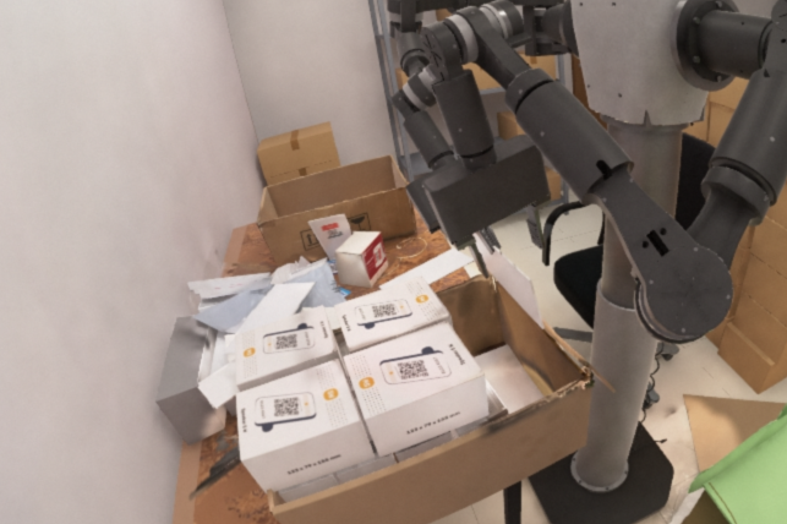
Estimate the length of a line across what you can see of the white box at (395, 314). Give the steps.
Actual span ≈ 15.4 cm
Endpoints: (342, 332), (440, 300)
Apparent span = √((440 - 342)² + (332 - 300)²) = 103 px
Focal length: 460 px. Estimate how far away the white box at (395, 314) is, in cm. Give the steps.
Depth = focal length × actual span / apparent span = 460 × 15.4 / 103 = 68.8 cm
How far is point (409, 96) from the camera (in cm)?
69.3
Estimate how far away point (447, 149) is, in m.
0.690
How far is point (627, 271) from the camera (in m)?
0.941
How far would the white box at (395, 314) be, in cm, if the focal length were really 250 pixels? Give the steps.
Depth = focal length × actual span / apparent span = 250 × 15.4 / 103 = 37.4 cm
